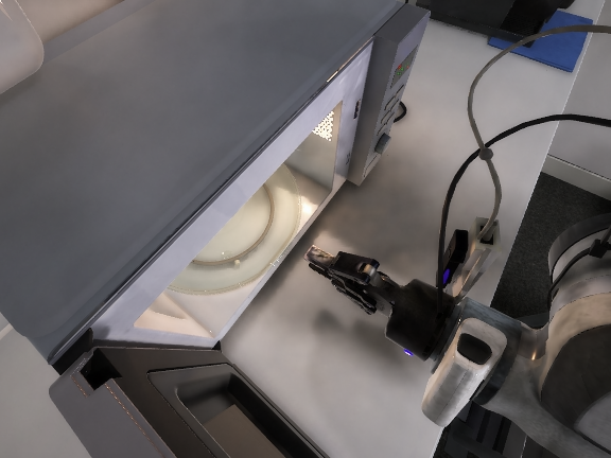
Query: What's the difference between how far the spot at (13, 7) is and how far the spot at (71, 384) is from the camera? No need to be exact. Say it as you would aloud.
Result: Four centimetres.
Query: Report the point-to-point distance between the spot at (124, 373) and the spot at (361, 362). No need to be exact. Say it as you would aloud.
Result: Thirty centimetres.
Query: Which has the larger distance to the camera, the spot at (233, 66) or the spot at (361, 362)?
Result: The spot at (361, 362).
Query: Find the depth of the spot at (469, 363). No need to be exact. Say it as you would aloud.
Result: Nineteen centimetres.
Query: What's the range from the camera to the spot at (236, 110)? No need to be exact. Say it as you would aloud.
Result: Twenty-two centimetres.
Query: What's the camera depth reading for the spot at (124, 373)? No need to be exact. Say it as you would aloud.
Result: Fifteen centimetres.
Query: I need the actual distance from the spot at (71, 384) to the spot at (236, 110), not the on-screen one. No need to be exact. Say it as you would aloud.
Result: Twenty centimetres.
